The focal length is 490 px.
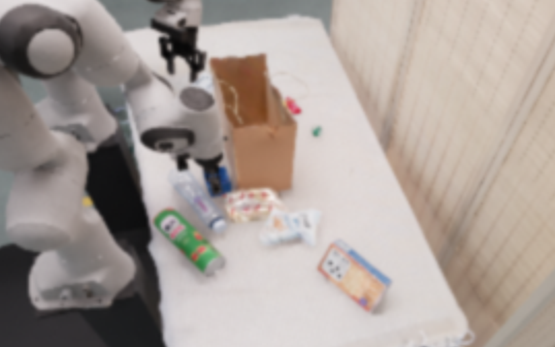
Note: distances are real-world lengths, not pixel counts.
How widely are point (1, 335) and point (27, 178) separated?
107.0cm

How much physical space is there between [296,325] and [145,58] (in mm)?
1079

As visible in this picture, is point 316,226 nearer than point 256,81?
Yes

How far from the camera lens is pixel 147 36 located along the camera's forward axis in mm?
1939

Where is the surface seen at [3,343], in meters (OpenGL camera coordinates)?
(-0.874, -0.576, -1.827)

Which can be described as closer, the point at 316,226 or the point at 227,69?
the point at 316,226

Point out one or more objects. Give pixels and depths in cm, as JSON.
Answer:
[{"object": "green chips can", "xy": [203, 257], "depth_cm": 129.4}, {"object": "clear plastic drink bottle", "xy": [209, 211], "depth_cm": 139.1}, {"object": "brown paper bag", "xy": [258, 133], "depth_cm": 132.2}]

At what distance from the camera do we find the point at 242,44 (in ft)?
6.342

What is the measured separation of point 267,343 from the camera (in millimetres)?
1203

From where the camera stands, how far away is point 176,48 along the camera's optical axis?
62.65 inches

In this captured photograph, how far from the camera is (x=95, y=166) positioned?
66.07 inches

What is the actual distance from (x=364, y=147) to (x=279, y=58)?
0.491 metres

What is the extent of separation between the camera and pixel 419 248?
53.82 inches

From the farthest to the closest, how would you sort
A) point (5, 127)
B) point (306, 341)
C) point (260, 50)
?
point (260, 50), point (306, 341), point (5, 127)

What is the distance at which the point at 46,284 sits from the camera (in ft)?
4.094

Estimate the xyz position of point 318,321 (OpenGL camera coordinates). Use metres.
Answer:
(0.102, -0.379, -1.235)

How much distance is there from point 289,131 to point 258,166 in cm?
14.5

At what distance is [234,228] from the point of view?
1.424 m
